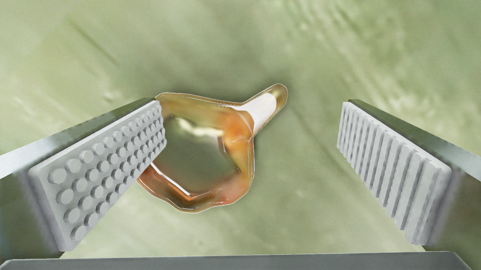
Q1. Does the TCP fall short of the glossy reddish-brown container located at (200,170) after 0.33 inches along its heading?
A1. Yep.

Q2. How far do I need to slide sideways to line up with the glossy reddish-brown container located at (200,170)? (in inches) Tell me briefly.
A2. Estimate: 1.4 inches to the left.

Q3. From the fingertips, how far forward (along the gripper axis) is the spot at pixel (347,32)? (in inches) Tell me briefly.
A3. Around 1.9 inches forward.

